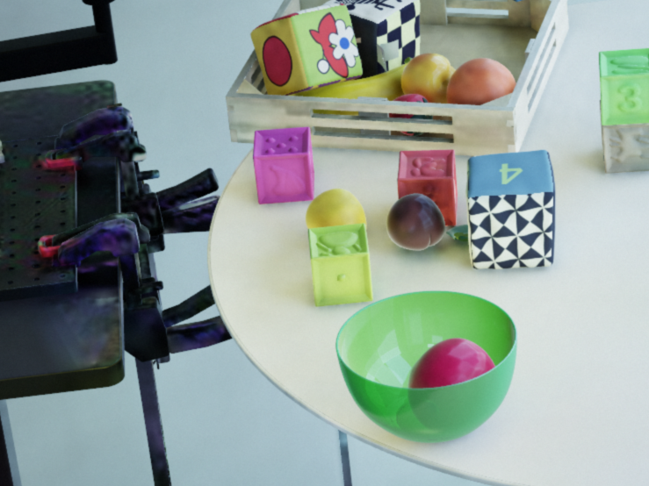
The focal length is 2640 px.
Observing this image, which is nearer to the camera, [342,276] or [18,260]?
[342,276]

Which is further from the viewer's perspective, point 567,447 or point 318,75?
point 318,75

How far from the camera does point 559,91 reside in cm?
274.9

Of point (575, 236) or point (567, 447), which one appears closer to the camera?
point (567, 447)

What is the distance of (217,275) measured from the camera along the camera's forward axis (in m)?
2.500

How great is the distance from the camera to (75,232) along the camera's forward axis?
2.597m

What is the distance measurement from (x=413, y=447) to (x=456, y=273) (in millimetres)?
275

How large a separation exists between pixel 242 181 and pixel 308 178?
0.290 ft

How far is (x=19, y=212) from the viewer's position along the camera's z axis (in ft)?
8.775

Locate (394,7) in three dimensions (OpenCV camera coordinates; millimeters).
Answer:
(73, -247, 2762)

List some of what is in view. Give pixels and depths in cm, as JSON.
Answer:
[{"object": "magenta block", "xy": [286, 155], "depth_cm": 257.5}, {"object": "green bowl", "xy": [401, 330], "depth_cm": 230.5}, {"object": "blue patterned cube", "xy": [497, 206], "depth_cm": 242.7}, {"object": "yellow green block", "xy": [342, 243], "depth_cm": 242.8}, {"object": "dark purple plum", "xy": [419, 215], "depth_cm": 247.0}]

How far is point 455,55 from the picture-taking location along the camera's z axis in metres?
2.825

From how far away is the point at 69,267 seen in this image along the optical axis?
257.3cm

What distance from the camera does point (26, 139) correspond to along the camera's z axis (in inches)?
110.57

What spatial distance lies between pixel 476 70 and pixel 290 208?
0.238m

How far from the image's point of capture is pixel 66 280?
2552mm

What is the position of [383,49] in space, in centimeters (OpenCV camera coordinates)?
(6.1, -20.2, 275.3)

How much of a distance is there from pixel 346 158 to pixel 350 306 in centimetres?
27.6
